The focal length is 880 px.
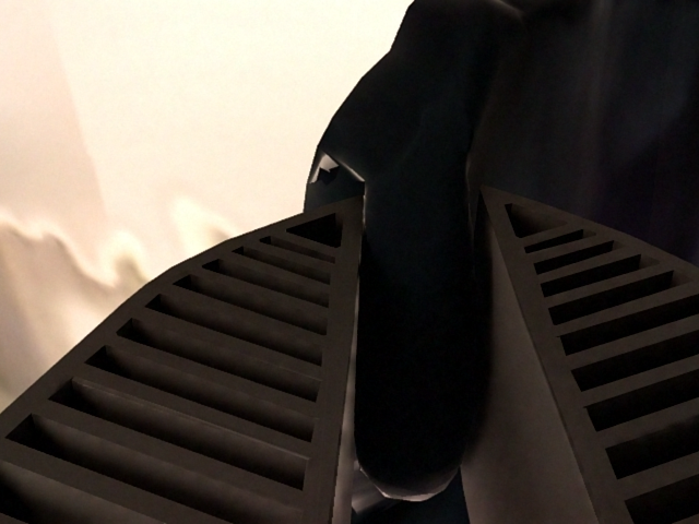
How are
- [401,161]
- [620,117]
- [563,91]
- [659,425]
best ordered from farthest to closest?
[620,117], [563,91], [401,161], [659,425]

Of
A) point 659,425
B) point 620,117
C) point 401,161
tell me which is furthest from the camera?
point 620,117

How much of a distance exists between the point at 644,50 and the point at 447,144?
6.1 cm

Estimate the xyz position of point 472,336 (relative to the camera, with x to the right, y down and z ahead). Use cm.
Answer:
(0.9, 0.6, 6.8)

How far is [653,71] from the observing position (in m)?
0.122

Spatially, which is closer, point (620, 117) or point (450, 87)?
point (450, 87)

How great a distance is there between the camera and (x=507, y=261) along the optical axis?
0.063 meters

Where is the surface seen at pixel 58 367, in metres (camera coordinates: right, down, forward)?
(-0.018, 0.006, 0.054)

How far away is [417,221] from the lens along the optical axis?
66mm

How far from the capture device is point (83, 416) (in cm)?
5.1

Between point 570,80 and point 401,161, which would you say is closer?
point 401,161

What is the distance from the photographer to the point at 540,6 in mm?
84

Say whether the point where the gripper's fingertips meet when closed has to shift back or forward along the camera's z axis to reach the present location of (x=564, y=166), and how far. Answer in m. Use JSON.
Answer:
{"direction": "forward", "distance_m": 0.024}

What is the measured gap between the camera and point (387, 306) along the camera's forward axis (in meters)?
0.066

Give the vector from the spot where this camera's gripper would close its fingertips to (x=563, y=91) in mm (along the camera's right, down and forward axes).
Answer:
(18, -25, 16)

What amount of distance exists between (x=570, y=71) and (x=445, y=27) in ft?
0.080

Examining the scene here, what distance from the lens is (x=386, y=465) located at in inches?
2.83

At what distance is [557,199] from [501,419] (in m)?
0.047

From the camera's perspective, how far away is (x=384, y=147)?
0.073 metres

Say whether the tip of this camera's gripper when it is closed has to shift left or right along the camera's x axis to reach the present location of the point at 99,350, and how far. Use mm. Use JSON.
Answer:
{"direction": "left", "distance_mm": 21}

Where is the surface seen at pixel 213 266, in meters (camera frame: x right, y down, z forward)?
(-0.010, 0.000, 0.065)

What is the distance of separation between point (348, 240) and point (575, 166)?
0.049 m

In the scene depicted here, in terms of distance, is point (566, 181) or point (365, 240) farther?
point (566, 181)

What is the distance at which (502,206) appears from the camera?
70mm

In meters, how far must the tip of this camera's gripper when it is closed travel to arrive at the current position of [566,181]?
0.037

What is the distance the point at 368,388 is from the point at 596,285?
0.019 metres
